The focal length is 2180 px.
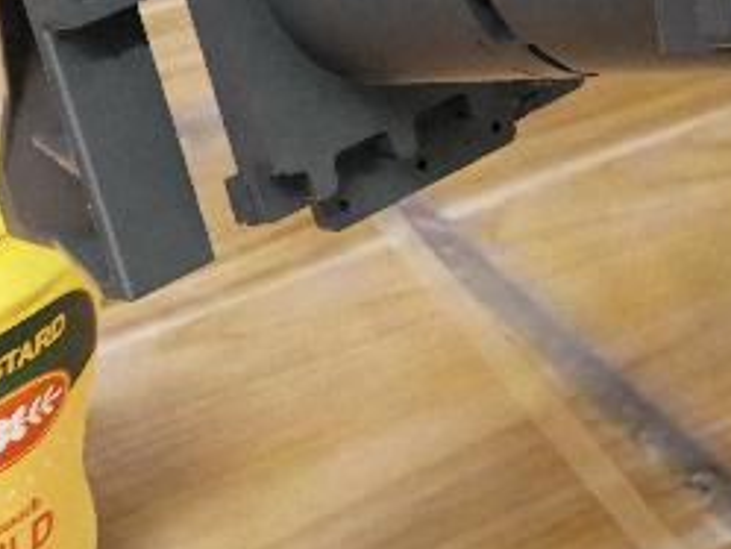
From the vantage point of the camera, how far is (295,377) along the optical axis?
2.467ft

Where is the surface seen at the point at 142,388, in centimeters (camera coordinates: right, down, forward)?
(-7.6, 3.9, 73.9)

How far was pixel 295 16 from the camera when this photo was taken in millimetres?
372

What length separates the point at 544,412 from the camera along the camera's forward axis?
752 mm

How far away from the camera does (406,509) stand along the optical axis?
0.710 m

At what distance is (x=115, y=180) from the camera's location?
0.385 metres

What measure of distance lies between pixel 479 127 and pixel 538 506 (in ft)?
1.050

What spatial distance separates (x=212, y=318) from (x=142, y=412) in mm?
55

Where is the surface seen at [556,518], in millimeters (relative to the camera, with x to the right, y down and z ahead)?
(61, 78, 714)

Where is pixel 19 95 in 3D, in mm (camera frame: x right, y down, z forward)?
(-68, -35, 426)

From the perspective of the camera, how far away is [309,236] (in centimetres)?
81.2

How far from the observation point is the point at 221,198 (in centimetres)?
82.4

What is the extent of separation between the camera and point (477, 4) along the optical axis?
0.341m

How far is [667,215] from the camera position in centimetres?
84.4
